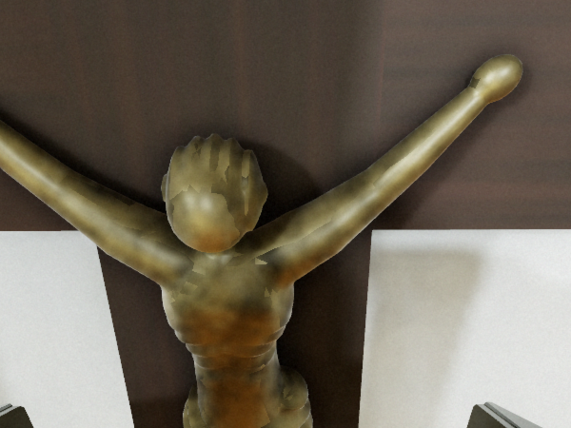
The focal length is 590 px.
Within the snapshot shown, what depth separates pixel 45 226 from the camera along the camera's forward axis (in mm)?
79

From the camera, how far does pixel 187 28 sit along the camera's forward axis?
2.58 inches

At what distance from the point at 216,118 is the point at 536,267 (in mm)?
78

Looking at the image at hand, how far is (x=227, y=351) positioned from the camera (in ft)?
0.24

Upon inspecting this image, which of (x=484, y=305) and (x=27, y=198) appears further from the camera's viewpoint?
(x=484, y=305)

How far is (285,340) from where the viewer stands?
8.8 centimetres

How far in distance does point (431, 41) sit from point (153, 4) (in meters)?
0.03

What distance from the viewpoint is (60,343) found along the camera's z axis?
0.14m

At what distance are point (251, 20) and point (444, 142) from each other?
2.5 centimetres

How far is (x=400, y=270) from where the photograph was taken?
0.12 metres

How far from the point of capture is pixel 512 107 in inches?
2.72

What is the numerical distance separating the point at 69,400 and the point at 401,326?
8.5 cm

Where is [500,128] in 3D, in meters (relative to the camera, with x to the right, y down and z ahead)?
(0.026, -0.010, 0.070)

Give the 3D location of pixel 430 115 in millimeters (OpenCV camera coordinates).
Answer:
(17, -12, 70)

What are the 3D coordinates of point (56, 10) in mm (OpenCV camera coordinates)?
(-25, -22, 65)

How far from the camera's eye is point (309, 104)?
0.228 feet

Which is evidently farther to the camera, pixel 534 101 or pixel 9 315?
pixel 9 315

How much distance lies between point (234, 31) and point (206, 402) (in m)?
0.05

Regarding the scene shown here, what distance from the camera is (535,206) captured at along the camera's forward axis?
0.248 feet

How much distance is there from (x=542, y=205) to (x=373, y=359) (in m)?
0.07

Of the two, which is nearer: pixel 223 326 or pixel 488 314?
pixel 223 326
